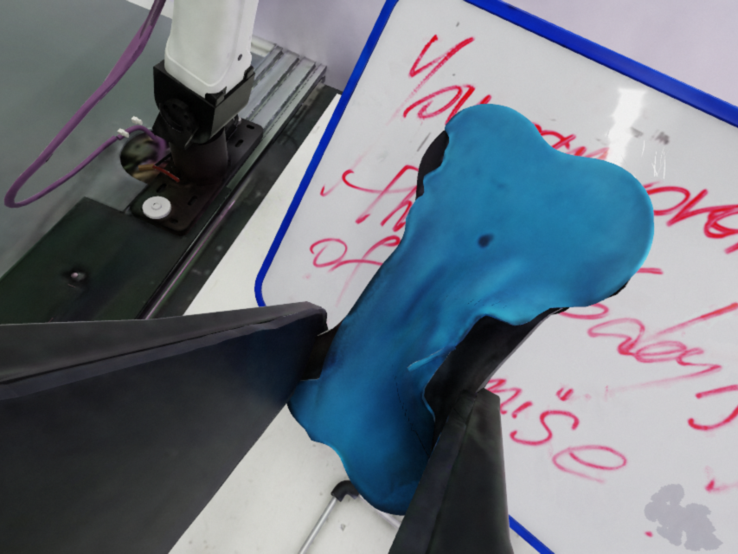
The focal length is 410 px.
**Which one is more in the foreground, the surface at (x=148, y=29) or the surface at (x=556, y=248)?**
surface at (x=556, y=248)

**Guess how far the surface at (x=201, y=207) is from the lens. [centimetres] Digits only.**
46.0

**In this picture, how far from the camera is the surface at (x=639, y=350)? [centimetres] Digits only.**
18.6

